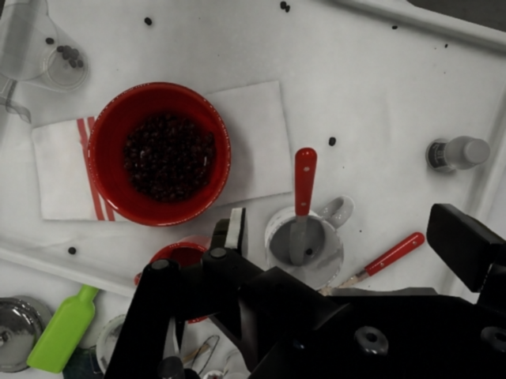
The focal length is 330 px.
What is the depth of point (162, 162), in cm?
40.6
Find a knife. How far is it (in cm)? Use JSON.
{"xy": [309, 169], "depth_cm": 26.2}
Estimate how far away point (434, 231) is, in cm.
14.8
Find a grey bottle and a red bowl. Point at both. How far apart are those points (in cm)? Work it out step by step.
Grey bottle: at (441, 160), depth ≈ 39.5 cm
Red bowl: at (152, 104), depth ≈ 39.7 cm
Offset across the image ≈ 35.6 cm
Depth offset = 39.7 − 39.5 = 0.2 cm
Straight-line distance = √(offset across the image² + depth offset²) = √(35.6² + 0.2²) = 35.6 cm
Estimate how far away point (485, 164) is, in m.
0.41
